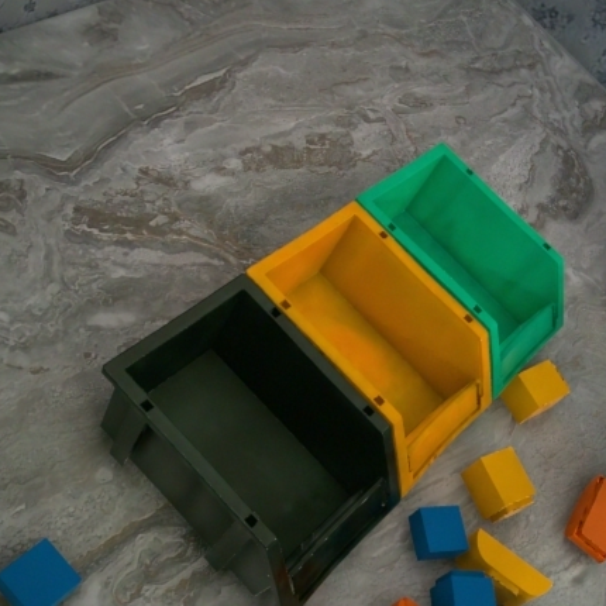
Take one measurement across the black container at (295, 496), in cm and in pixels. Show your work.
Real size ≈ 18.8 cm
Edge pixels: (149, 335), (352, 550)
Apparent size = √((352 − 149)² + (550 − 335)²) = 296 px
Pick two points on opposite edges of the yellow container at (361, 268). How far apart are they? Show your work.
Real size ≈ 18.3 cm
Edge pixels: (313, 227), (457, 434)
Apparent size = √((457 − 313)² + (434 − 227)²) = 252 px
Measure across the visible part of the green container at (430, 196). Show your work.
Real size ≈ 18.5 cm
Edge pixels: (411, 162), (540, 347)
Apparent size = √((540 − 411)² + (347 − 162)²) = 226 px
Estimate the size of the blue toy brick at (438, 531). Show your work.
Real size ≈ 3.7 cm
Edge pixels: (411, 537), (463, 527)
Apparent size = √((463 − 411)² + (537 − 527)²) = 53 px
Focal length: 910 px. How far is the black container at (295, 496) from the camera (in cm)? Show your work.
Distance = focal length × real size ÷ apparent size = 910 × 18.8 ÷ 296 = 57.8 cm
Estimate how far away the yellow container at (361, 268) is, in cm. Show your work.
Distance = focal length × real size ÷ apparent size = 910 × 18.3 ÷ 252 = 66.1 cm
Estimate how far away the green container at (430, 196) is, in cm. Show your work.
Distance = focal length × real size ÷ apparent size = 910 × 18.5 ÷ 226 = 74.5 cm
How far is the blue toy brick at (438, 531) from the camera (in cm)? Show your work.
Distance = focal length × real size ÷ apparent size = 910 × 3.7 ÷ 53 = 63.5 cm
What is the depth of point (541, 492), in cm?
70.9
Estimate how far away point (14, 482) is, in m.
0.545
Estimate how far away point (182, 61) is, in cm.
79.0
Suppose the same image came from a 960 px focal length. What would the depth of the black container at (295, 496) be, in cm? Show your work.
Distance = focal length × real size ÷ apparent size = 960 × 18.8 ÷ 296 = 61.0 cm
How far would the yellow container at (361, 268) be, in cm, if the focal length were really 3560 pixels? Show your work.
Distance = focal length × real size ÷ apparent size = 3560 × 18.3 ÷ 252 = 258.5 cm
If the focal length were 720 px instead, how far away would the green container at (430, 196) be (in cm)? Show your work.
Distance = focal length × real size ÷ apparent size = 720 × 18.5 ÷ 226 = 58.9 cm
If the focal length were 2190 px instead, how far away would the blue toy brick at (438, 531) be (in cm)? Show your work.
Distance = focal length × real size ÷ apparent size = 2190 × 3.7 ÷ 53 = 152.9 cm
